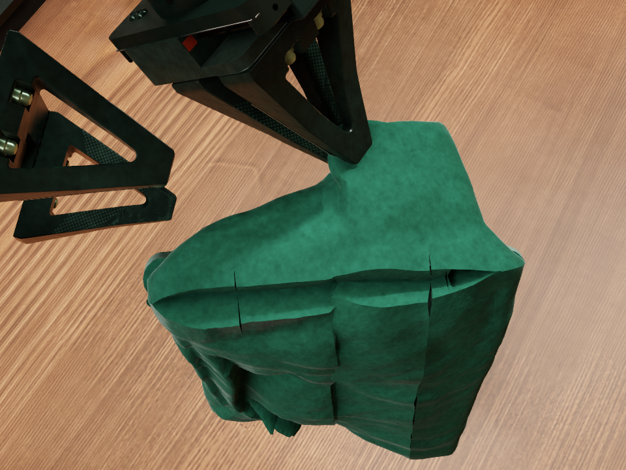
Depth estimate for point (522, 130), please. [centimeters]
80.6 centimetres
Taking depth into account, what's the distance between the green cloth located at (383, 264) and point (250, 408)? [centimeters]
18.2 centimetres
Depth reading at point (250, 408)? [centimeters]
57.4 centimetres
Given the green cloth located at (383, 264) and point (518, 153), return the one farther from the camera.
point (518, 153)
Can you tell me which is farther away, point (439, 411) or point (69, 181)?
point (439, 411)
How far off is point (518, 153) from point (258, 232)? [centimeters]
40.8 centimetres
